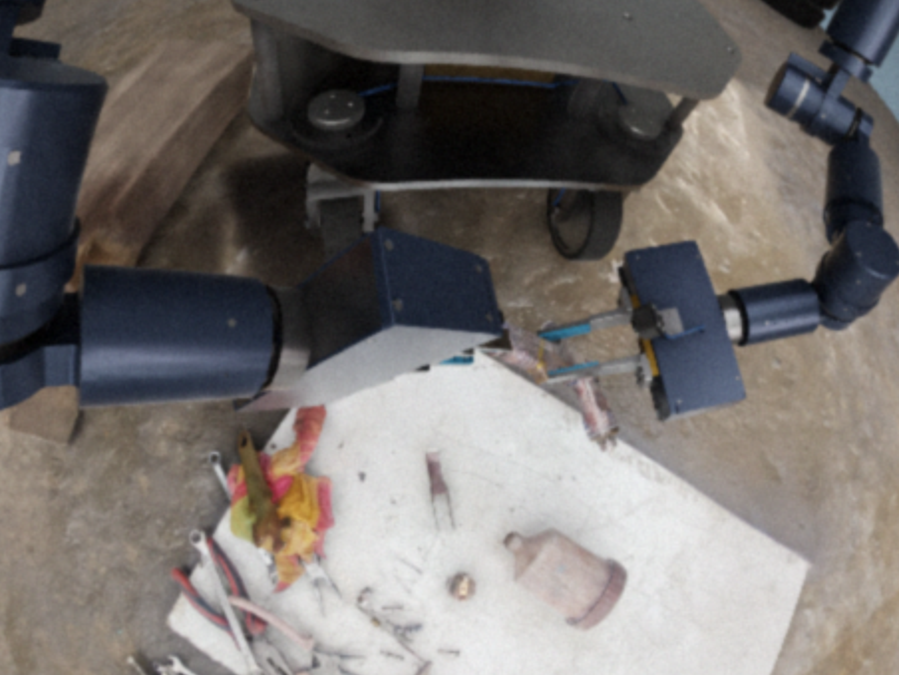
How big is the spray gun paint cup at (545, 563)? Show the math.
True size ≈ 12.8 cm
Endpoints: (505, 539), (600, 597)
Apparent size = √((600 − 505)² + (597 − 539)²) = 111 px
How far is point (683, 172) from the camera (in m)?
0.869
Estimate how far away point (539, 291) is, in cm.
68.4
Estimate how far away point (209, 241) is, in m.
0.562
